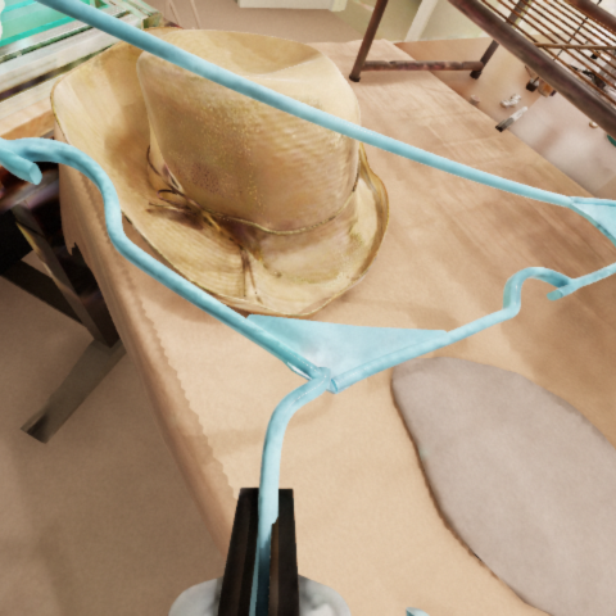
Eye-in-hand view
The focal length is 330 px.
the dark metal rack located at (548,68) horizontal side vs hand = right
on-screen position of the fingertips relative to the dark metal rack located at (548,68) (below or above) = below
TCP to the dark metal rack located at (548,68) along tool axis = 27.4 centimetres
